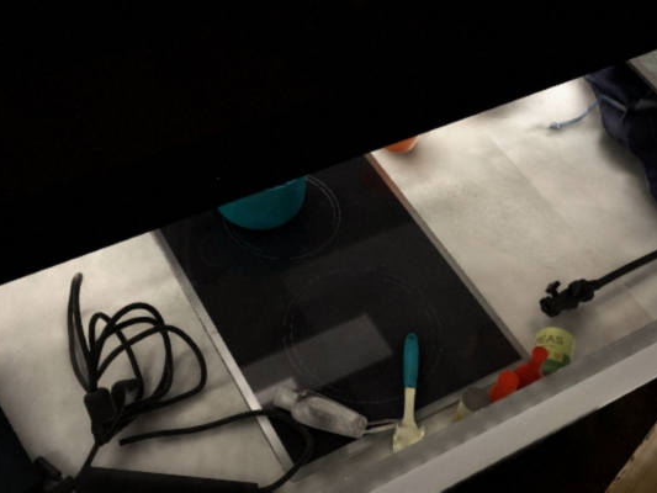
How far apart are the pasta server at 411,372 and the coiled black cable at 105,411 in real space, point to point?
Approximately 12.4 in.
Say how far the spot at 286,121 is from the small translucent bottle at 314,417.
Approximately 22.7 in.
how far away is the small translucent bottle at 314,417 from the camera in this shot
Approximately 36.4 in.
